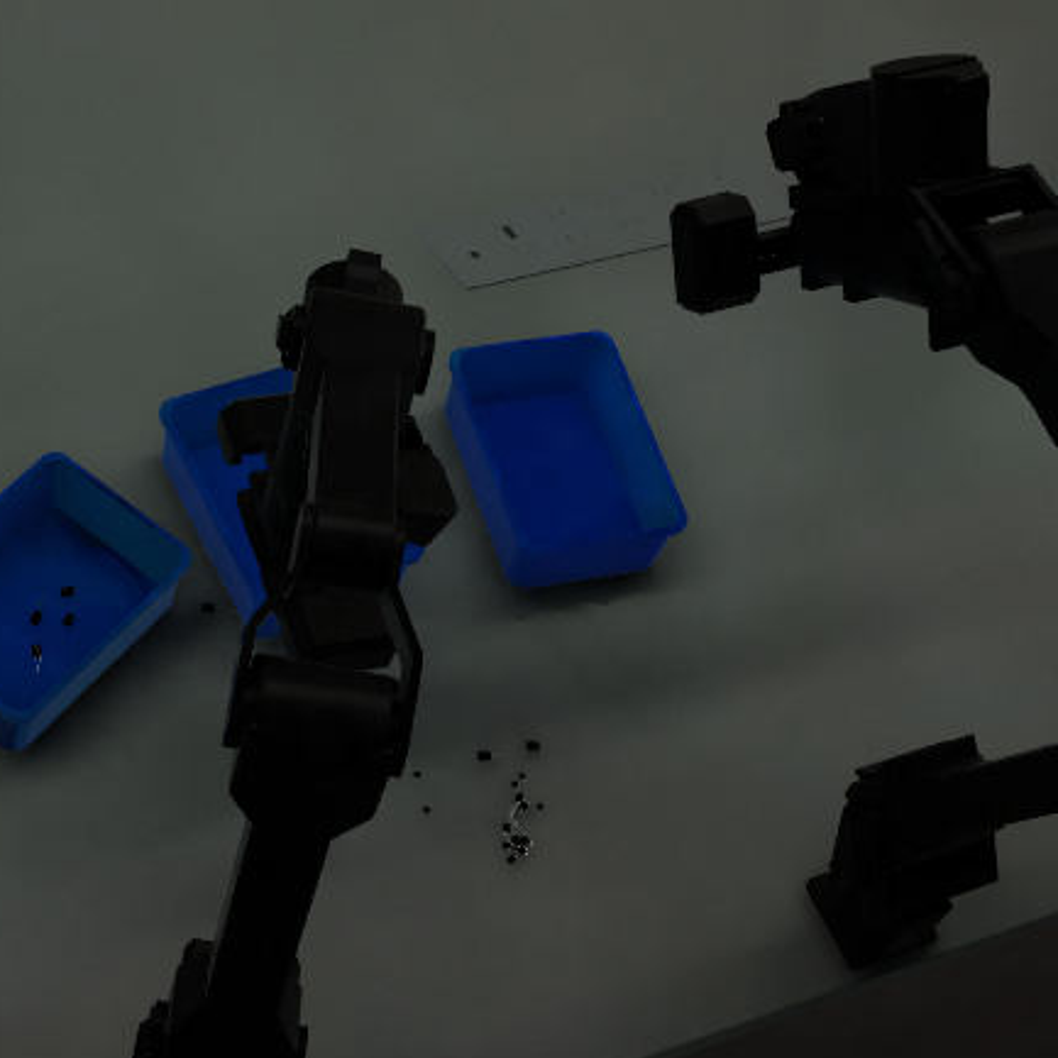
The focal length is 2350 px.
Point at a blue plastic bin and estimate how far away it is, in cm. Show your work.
Pixel: (592, 448)
Opposite edges: (519, 339), (607, 576)
Size in the image = √((607 - 519)² + (576 - 339)²) = 253 px
Physical size ≈ 17.8 cm
Distance from the camera = focal length × physical size / size in the image = 2350 × 17.8 / 253 = 165.3 cm
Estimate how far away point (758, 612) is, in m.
1.60
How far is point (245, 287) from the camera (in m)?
1.69
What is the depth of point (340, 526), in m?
1.08
